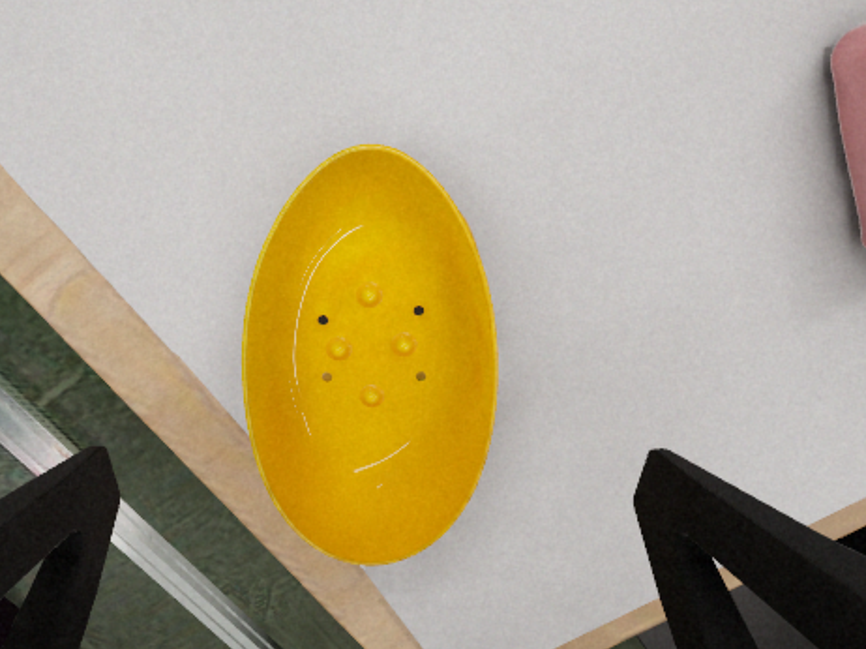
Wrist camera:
How broad is the yellow soap dish?
(A) 0.141m
(B) 0.072m
-> (B) 0.072m
